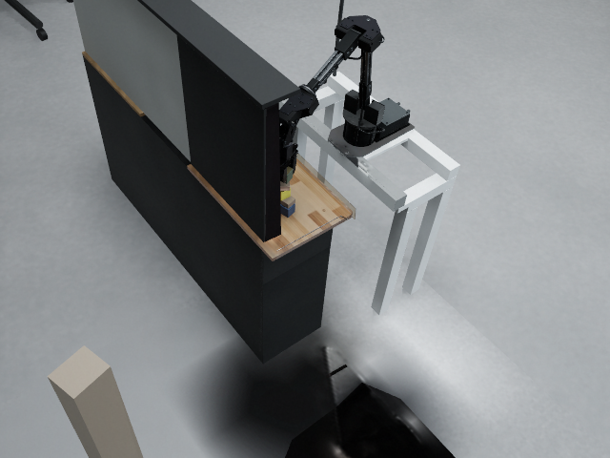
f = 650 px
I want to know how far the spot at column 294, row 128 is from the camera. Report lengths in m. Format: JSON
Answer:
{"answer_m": 1.42}
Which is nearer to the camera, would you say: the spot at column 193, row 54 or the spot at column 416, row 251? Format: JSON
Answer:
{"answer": "spot at column 193, row 54"}
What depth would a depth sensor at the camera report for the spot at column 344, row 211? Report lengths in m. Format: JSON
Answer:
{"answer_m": 1.63}
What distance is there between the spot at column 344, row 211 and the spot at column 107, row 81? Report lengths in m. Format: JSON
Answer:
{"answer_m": 0.87}
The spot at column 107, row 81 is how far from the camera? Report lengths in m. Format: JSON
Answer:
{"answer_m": 1.96}
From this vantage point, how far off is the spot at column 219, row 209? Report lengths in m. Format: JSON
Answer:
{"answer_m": 1.67}
